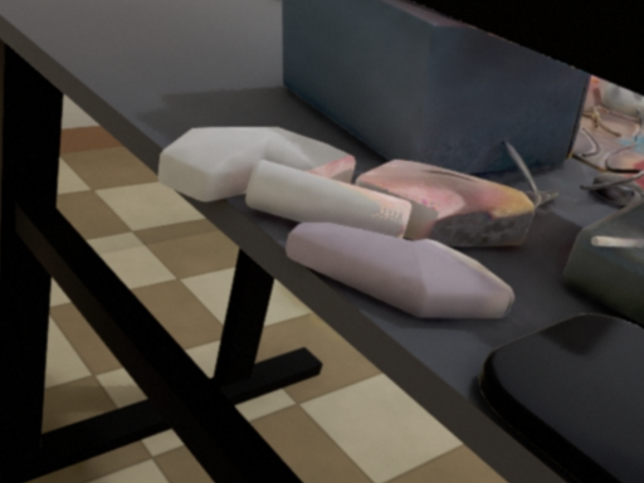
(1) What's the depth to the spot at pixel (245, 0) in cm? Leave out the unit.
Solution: 76
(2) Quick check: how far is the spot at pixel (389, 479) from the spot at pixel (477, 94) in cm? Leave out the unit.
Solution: 97
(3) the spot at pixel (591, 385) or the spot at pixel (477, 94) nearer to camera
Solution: spot at pixel (591, 385)
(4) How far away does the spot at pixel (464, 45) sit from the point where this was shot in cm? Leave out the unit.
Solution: 42
